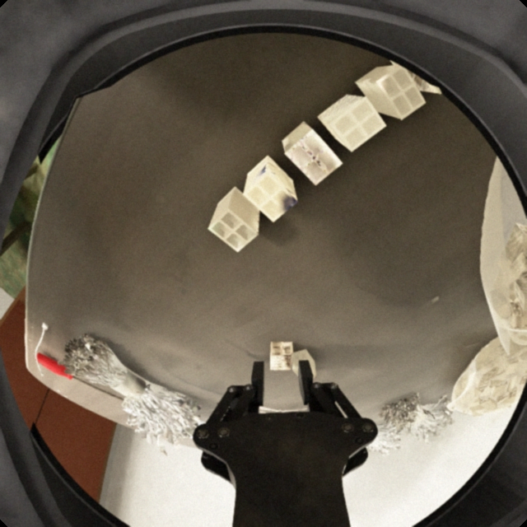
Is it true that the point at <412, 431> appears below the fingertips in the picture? yes
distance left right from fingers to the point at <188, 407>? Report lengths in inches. 4 in left
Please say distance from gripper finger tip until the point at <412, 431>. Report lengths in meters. around 0.38 m
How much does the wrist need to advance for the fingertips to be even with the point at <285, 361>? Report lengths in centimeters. around 2 cm
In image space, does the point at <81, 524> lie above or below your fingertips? below
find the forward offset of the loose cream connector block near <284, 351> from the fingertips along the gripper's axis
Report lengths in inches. around 1 in
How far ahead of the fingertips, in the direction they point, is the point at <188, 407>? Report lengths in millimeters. around 76 mm
